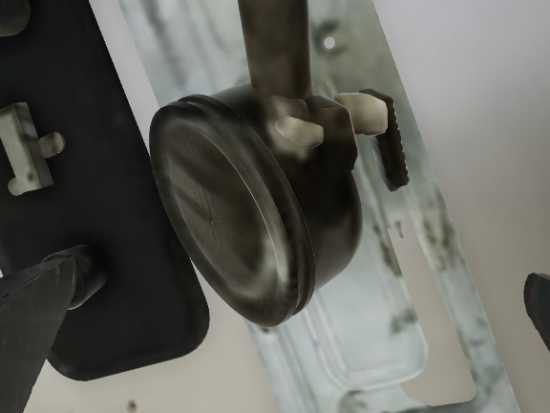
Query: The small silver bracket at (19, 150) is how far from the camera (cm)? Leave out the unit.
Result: 23.3
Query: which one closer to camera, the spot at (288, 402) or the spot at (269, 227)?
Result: spot at (269, 227)
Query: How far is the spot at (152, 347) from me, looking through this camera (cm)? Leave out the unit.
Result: 24.6
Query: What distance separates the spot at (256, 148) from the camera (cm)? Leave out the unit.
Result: 16.2
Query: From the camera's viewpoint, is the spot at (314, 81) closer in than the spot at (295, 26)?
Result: no
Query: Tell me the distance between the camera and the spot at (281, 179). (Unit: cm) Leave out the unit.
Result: 16.1
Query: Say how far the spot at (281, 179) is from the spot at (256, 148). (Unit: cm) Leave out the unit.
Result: 1.0
